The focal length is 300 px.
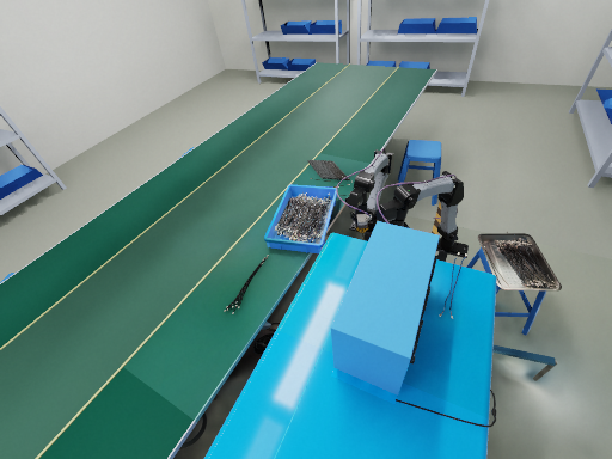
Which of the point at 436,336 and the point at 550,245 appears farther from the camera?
the point at 550,245

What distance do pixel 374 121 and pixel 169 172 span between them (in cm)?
157.1

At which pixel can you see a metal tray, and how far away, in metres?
[495, 257], 1.647 metres

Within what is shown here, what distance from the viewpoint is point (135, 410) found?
1.04 meters

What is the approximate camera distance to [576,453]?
138.3 centimetres

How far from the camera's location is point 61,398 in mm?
1090

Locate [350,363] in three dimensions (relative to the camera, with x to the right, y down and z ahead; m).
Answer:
(0.116, 0.349, 0.787)

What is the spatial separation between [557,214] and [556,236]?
0.867 feet

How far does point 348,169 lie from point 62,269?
1.67 m

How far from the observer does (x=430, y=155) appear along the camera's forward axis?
94.53 inches

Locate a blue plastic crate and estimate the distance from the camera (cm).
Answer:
(279, 242), 143.4 cm

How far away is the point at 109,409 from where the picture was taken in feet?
3.44

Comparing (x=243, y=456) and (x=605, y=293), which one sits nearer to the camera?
(x=243, y=456)

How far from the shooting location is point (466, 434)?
72.1cm

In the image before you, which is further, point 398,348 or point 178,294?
point 178,294

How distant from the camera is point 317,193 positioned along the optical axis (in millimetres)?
1718

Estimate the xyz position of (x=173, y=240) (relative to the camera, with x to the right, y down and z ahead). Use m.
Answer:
(-0.705, 0.061, 1.620)

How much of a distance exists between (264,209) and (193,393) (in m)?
0.97

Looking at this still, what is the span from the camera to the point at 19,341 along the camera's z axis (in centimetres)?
127.8
